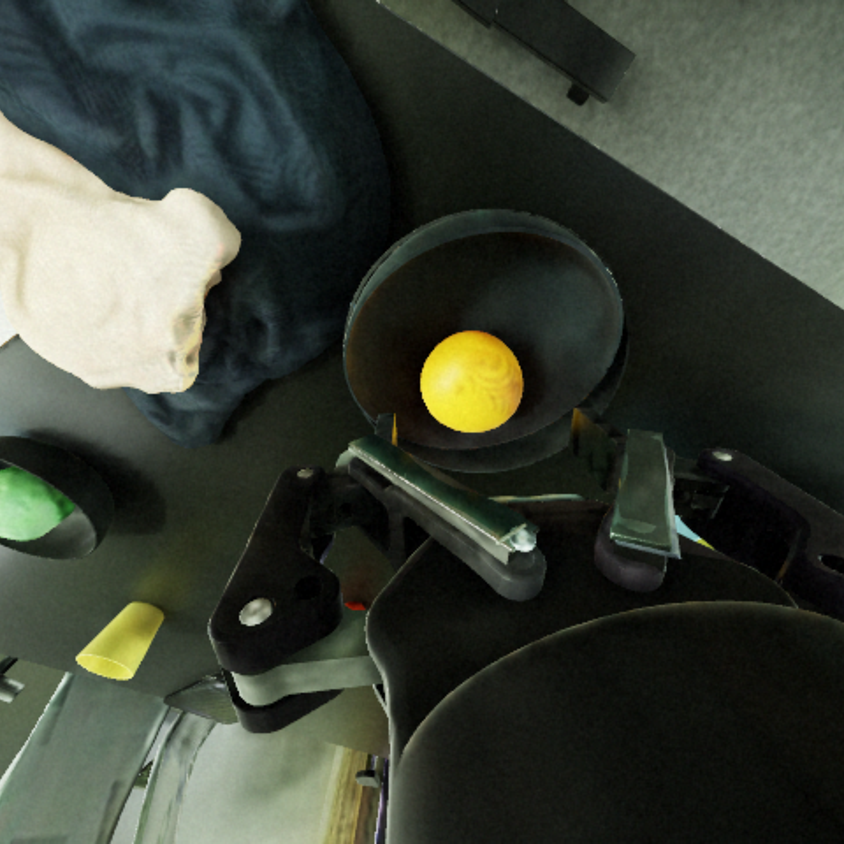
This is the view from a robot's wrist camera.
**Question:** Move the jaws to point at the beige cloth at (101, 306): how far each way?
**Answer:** Left 18.6 cm; up 4.8 cm

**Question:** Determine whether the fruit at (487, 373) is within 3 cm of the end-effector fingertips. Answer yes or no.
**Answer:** No

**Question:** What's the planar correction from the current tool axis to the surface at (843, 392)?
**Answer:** Right 29.2 cm; down 2.2 cm

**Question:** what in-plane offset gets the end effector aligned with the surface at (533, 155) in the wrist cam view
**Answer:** Right 4.1 cm; up 12.4 cm

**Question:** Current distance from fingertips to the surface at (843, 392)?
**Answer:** Roughly 30.5 cm

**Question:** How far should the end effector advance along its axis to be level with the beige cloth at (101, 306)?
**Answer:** Roughly 3.8 cm

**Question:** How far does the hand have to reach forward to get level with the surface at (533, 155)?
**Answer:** Roughly 9.4 cm

